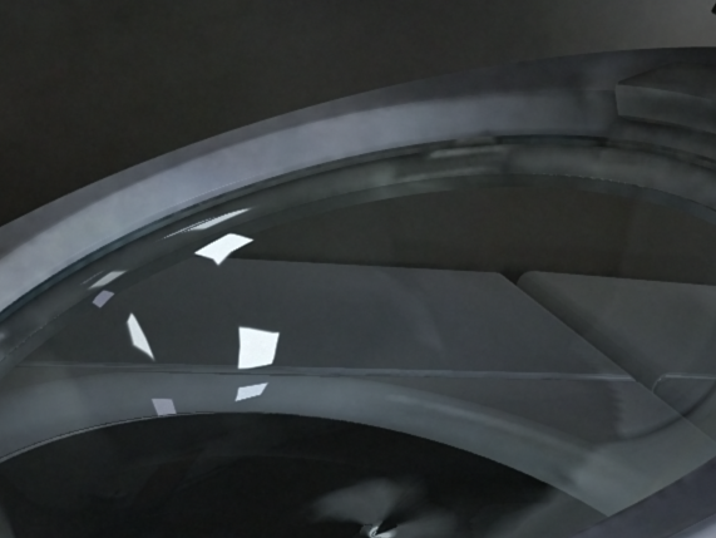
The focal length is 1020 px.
The direct distance between the surface at column 551, row 161 and the surface at column 675, row 30 works out to 25 inches.
Comparing how far the surface at column 700, row 131 and the surface at column 45, row 172 are from the camera, the farther is the surface at column 45, row 172.
The camera is separated from the surface at column 559, row 116 by 22 inches.
As for the surface at column 551, row 161 and the surface at column 675, row 30, the farther away is the surface at column 675, row 30.
The camera is separated from the surface at column 273, row 98 by 39 inches.
